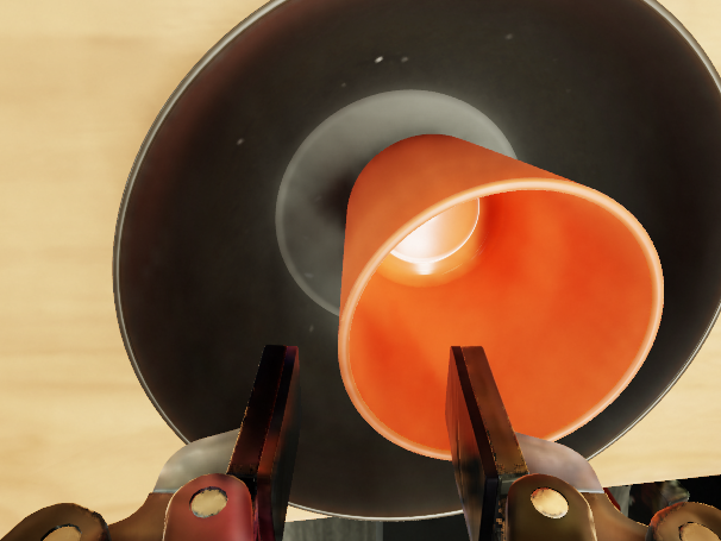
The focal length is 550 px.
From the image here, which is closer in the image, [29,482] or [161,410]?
[161,410]

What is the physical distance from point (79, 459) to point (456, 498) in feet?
0.537

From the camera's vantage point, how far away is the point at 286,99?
170mm

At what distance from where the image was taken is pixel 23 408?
227 mm

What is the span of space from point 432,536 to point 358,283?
47.58 inches

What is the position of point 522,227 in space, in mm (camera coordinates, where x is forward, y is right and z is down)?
(184, 54, -14)

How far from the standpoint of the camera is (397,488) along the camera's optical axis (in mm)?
195

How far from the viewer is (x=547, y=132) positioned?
0.619 ft

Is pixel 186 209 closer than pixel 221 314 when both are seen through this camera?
Yes

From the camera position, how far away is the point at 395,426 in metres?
0.140

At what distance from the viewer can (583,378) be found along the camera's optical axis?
0.149m

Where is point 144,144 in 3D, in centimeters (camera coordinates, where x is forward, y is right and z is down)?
(12.0, -4.7, -2.7)

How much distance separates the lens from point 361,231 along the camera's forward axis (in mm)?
137

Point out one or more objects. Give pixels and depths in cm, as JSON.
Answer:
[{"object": "orange cup", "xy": [502, 282], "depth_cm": 18.9}]

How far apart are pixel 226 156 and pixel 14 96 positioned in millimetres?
70

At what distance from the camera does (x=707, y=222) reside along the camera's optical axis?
16.1 cm

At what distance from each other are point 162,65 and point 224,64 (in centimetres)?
6.1

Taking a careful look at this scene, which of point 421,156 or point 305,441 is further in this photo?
point 305,441
